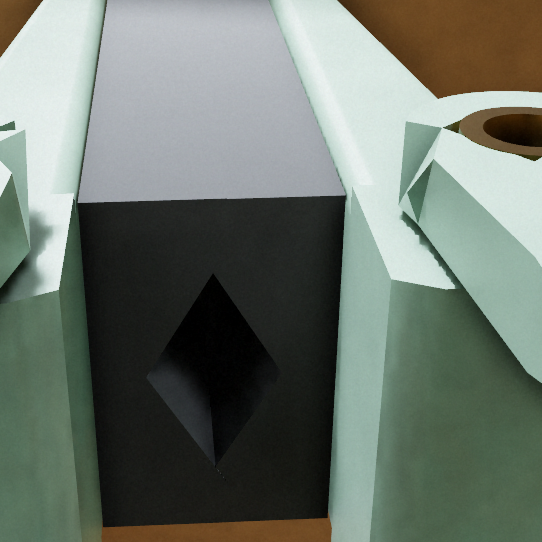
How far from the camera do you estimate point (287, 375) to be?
59mm

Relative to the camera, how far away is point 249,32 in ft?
0.265

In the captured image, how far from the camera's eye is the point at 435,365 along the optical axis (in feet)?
0.147

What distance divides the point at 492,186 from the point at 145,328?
0.075ft

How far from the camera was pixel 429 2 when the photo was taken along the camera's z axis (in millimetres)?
100

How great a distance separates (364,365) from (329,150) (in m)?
0.015

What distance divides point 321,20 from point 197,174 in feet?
0.095

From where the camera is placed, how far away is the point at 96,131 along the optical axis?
6.2 cm

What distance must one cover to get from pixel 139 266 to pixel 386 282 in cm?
1.5

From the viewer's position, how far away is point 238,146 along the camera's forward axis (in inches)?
2.35

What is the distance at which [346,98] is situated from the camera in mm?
64

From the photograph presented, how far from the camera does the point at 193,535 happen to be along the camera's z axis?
167 millimetres

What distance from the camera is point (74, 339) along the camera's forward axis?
0.159 feet

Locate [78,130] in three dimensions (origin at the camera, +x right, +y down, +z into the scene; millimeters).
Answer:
(-11, -8, 60)

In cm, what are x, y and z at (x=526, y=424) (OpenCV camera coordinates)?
(1.1, 0.7, 4.7)

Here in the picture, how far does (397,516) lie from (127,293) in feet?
0.059

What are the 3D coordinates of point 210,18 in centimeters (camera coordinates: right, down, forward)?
(-0.5, -2.0, 8.4)

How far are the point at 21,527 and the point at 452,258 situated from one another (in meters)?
0.022
